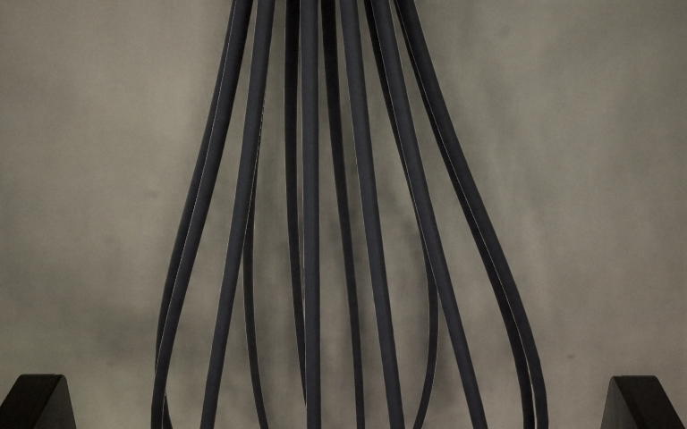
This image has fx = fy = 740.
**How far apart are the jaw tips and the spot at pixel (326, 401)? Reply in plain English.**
From the end effector fingertips to the spot at pixel (326, 401) it is 2.4cm.

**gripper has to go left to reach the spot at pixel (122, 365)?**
Yes.

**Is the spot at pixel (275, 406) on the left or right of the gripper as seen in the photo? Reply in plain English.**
Relative to my fingers, the spot at pixel (275, 406) is on my left.

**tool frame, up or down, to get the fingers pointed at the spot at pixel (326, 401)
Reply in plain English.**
To aim directly at the spot at pixel (326, 401), the end effector must shift, in its own frame, down.

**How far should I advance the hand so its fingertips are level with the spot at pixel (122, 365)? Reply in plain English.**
Along the gripper's pointing direction, the spot at pixel (122, 365) lies ahead of the fingertips by 1.1cm.

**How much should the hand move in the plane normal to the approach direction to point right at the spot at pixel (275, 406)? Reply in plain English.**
To center the spot at pixel (275, 406) on the tool axis, the gripper moves 1.3cm to the left and 2.0cm down.

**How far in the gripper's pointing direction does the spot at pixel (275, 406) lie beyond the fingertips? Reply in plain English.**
The along-axis distance from the fingertips to the spot at pixel (275, 406) works out to 1.5cm.

